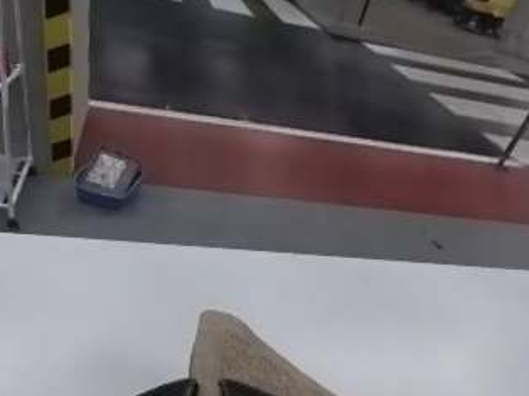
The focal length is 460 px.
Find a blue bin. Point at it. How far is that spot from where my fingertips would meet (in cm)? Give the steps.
Where the fingertips would meet: at (208, 391), depth ≈ 19.6 cm
Blue bin: at (112, 172), depth ≈ 190.3 cm
Forward = object depth − fingertip depth = 190.3 − 19.6 = 170.7 cm
Right of the fingertips ≈ -45.4 cm
Down from the fingertips ≈ -43.7 cm
Straight-line distance = √(forward² + right² + down²) = √(170.7² + (-45.4)² + (-43.7)²) = 182.0 cm
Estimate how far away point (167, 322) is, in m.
0.379
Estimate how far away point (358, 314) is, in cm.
43.4
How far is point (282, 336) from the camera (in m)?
0.392
